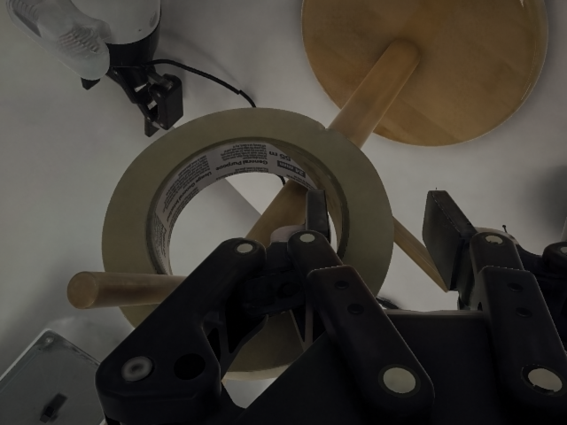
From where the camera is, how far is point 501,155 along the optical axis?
0.322 m

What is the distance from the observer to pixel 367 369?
0.246 ft

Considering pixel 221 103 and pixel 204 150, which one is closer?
pixel 204 150

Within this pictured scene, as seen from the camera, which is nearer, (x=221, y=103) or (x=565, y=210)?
(x=565, y=210)

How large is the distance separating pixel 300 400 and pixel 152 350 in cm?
3.1

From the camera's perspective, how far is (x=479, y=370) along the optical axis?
0.082 meters

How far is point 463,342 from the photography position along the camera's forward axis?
0.089 m

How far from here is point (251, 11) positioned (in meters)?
0.346

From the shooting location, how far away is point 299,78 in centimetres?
37.3

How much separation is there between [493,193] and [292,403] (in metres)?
0.330

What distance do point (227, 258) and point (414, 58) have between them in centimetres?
21.7

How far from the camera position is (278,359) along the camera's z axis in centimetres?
14.3

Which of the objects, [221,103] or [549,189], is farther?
[221,103]

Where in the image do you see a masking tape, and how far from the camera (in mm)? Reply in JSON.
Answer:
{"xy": [151, 216], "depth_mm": 170}

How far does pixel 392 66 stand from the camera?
26.2 cm

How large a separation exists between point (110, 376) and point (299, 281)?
0.058 m

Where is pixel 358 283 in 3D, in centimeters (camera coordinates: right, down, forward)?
(1.7, 1.6, 9.7)

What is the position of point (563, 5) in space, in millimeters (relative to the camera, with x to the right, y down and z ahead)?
(152, -112, 230)
